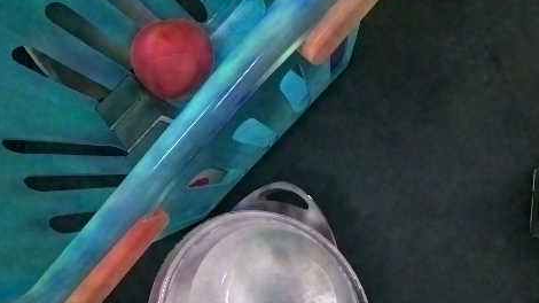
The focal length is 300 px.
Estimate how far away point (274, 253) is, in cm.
20.4
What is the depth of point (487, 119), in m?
0.182
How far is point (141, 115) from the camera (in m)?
0.205
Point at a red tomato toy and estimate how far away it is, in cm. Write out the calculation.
Pixel: (180, 65)
Edges: (172, 18), (172, 99)
Size in the image = 99 − 18 = 81 px
True size ≈ 5.5 cm
Distance = focal length × true size ÷ size in the image = 300 × 5.5 ÷ 81 = 20.4 cm
